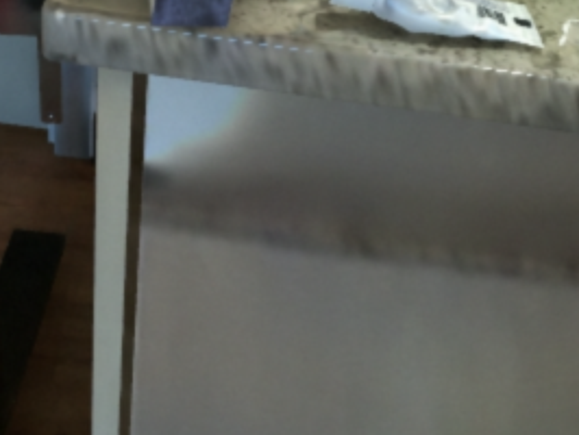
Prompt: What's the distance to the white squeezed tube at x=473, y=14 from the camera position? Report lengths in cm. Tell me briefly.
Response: Looking through the camera, the white squeezed tube at x=473, y=14 is about 49.6 cm away.

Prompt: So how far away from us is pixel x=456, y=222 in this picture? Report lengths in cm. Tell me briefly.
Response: Pixel x=456, y=222 lies at roughly 58.6 cm from the camera.

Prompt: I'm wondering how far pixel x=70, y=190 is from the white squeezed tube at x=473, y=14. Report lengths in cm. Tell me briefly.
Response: The estimated distance from pixel x=70, y=190 to the white squeezed tube at x=473, y=14 is 122.6 cm.

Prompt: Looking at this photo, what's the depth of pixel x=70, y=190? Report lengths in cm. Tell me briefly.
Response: The range from the camera to pixel x=70, y=190 is 165.0 cm.

